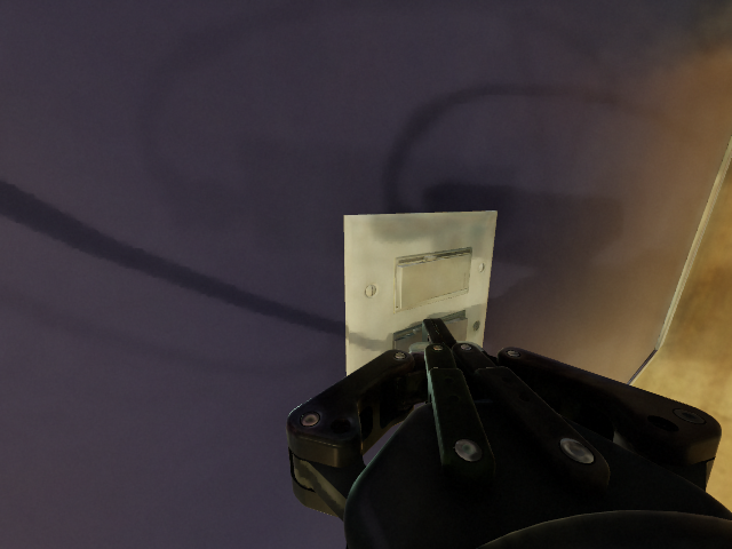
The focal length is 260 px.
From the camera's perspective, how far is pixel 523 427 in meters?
0.071

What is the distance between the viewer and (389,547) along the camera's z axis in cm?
5.0

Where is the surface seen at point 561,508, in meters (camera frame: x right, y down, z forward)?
(0.041, 0.049, 0.055)

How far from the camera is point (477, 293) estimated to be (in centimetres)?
19.5

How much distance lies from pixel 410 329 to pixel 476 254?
73mm

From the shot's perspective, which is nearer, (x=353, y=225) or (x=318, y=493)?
(x=318, y=493)

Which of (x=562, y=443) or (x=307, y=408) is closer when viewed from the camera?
(x=562, y=443)

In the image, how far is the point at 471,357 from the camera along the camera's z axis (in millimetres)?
110

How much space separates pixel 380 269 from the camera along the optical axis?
142 mm

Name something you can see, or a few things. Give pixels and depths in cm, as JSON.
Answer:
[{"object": "switch plate", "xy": [392, 243], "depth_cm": 14.2}, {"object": "light switch", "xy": [421, 286], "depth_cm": 15.8}]

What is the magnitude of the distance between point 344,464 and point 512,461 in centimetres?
4.4

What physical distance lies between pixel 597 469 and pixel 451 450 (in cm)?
3.1

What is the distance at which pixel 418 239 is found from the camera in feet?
0.498

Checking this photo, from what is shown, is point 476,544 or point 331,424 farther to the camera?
point 331,424

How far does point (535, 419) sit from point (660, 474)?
2.6 cm

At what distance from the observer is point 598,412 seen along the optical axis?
9.7cm

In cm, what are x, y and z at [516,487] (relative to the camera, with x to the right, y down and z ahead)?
(3.4, 4.9, 6.0)

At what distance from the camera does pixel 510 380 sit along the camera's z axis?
8.8 cm
